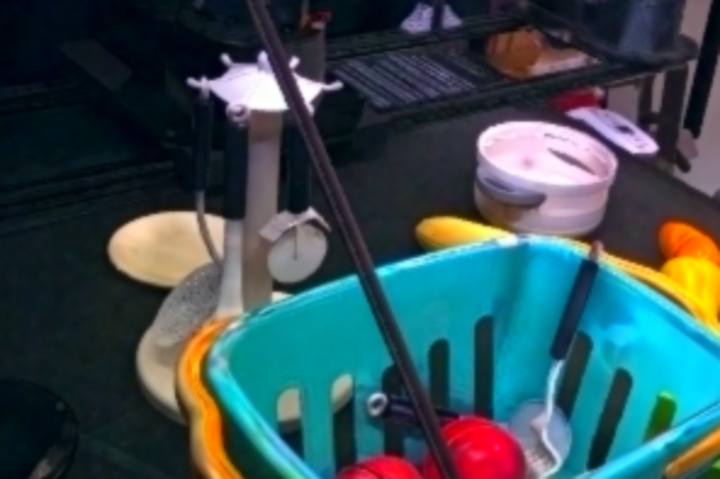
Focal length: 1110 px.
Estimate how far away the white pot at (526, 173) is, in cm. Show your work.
Real size ≈ 10.8 cm
Opposite edges: (477, 173), (610, 186)
Size in pixels = sqrt((610 - 477)^2 + (186 - 173)^2) = 134 px
Depth = focal length * real size / size in pixels = 1110 * 10.8 / 134 = 89.5 cm
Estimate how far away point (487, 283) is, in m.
0.629
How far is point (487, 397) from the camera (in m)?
0.709
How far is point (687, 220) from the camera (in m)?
0.973
